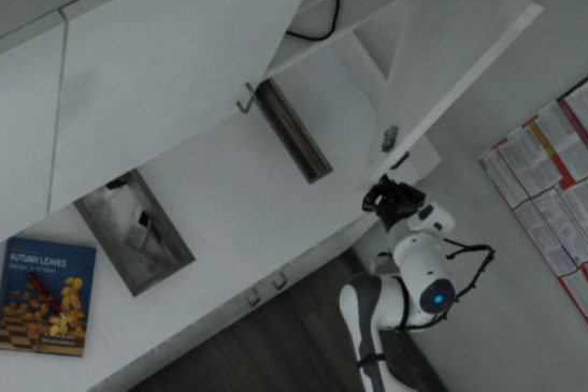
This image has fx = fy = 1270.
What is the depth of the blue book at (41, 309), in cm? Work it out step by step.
True size ≈ 24.3 cm
Edges: (36, 353), (50, 241)
Apparent size = sqrt((50 - 36)^2 + (353 - 241)^2) = 113 px
Depth = focal length * true size / apparent size = 1270 * 24.3 / 113 = 273.1 cm
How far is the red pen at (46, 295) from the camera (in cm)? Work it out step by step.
True size ≈ 13.5 cm
Edges: (26, 269), (64, 318)
Apparent size = sqrt((64 - 26)^2 + (318 - 269)^2) = 62 px
Depth = focal length * true size / apparent size = 1270 * 13.5 / 62 = 276.5 cm
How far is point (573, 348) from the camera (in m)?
2.92
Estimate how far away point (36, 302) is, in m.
2.73
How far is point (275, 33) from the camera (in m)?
2.12
